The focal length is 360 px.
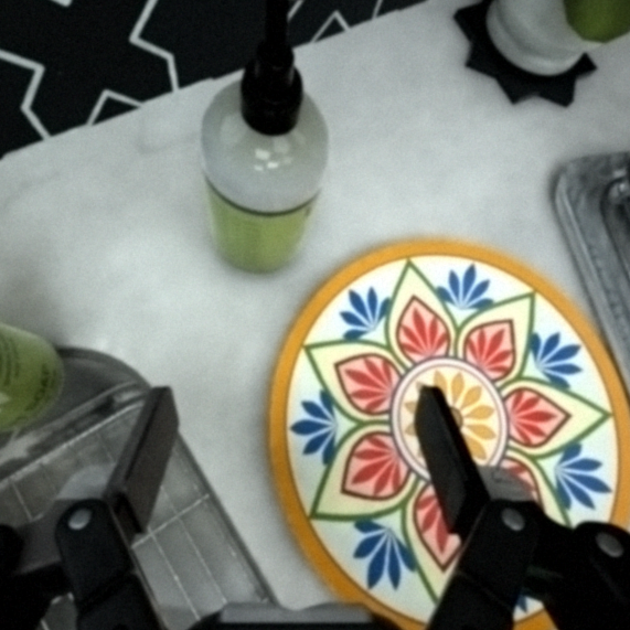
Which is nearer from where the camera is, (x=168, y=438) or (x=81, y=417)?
(x=168, y=438)

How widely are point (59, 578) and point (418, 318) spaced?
0.26 m

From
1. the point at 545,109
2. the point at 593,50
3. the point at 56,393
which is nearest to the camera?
the point at 56,393

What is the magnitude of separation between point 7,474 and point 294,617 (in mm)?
520

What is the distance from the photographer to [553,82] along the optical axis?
382 mm

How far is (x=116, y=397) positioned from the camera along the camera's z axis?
45.1 centimetres

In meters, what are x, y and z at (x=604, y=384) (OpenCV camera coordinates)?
(0.224, 0.054, 0.290)

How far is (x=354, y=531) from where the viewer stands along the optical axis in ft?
0.77

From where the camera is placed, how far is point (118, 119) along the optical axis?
288mm

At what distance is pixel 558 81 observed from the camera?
1.260 ft

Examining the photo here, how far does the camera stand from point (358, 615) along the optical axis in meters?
0.07

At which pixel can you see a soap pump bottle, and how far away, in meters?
(242, 168), 0.166 meters

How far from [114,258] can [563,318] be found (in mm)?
350

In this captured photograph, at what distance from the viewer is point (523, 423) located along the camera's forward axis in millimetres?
285

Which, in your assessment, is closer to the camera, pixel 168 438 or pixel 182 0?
pixel 168 438

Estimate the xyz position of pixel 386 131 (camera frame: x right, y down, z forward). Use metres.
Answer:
(0.065, -0.167, 0.337)

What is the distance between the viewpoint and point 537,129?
1.227 ft

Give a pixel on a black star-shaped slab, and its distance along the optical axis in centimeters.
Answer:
[479, 57], 37.1 centimeters

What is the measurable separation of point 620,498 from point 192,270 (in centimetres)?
35.2
